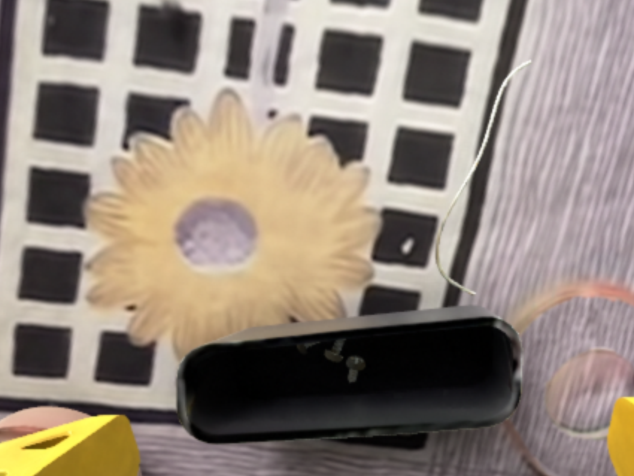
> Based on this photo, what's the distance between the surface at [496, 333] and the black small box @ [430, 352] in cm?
1.8
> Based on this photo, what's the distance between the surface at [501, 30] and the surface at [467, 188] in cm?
4.0
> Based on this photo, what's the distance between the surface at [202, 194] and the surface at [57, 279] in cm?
4.5
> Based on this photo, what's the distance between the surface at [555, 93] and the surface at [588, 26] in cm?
1.8
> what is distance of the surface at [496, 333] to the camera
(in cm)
11.4
